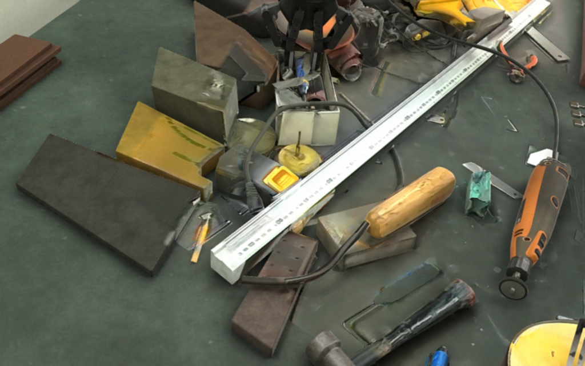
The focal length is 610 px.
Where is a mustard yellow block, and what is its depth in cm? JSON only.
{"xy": [137, 147], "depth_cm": 78.3}
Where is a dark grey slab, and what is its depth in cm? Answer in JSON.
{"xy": [153, 218], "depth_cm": 70.3}
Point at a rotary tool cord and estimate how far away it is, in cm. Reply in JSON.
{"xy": [555, 154], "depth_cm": 84.2}
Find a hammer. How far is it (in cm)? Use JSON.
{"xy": [452, 298], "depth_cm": 63.6}
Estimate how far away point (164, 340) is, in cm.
59.8
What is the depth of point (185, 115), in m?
0.83
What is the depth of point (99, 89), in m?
0.92
